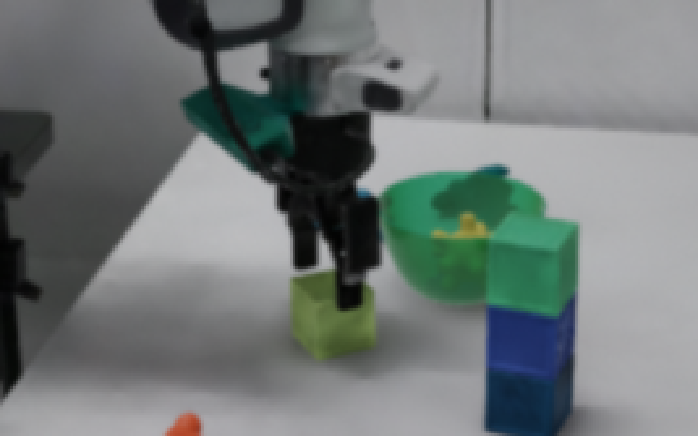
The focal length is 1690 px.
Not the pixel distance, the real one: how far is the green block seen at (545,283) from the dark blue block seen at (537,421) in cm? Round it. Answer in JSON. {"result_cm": 12}
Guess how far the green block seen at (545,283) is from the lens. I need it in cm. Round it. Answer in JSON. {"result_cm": 123}
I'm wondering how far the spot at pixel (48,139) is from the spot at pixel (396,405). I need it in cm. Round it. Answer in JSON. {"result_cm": 47}
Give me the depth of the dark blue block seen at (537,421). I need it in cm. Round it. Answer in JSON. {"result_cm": 128}
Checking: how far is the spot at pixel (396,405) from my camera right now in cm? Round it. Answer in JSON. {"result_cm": 134}
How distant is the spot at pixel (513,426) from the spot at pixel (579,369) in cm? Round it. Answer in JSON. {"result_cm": 12}
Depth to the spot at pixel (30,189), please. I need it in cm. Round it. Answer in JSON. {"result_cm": 207}
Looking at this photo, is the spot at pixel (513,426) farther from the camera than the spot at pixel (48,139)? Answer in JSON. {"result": false}
